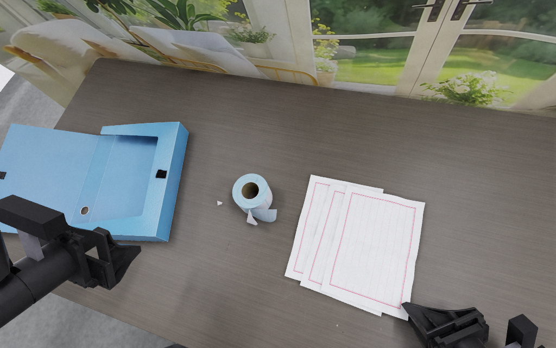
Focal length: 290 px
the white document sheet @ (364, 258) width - 17.7 cm
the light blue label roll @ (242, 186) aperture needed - 8.5 cm
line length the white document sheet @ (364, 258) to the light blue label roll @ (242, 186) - 31.7 cm
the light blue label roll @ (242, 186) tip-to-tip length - 12.2 cm
